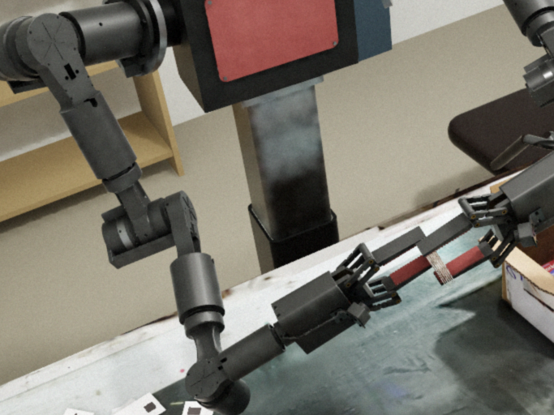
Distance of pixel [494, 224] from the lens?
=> 110 cm, roughly.
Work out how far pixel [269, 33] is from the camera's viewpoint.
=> 149 cm from the camera.
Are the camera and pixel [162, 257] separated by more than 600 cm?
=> No.
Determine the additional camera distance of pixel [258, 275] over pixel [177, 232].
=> That's about 151 cm.
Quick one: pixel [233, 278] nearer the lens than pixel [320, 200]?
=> No.
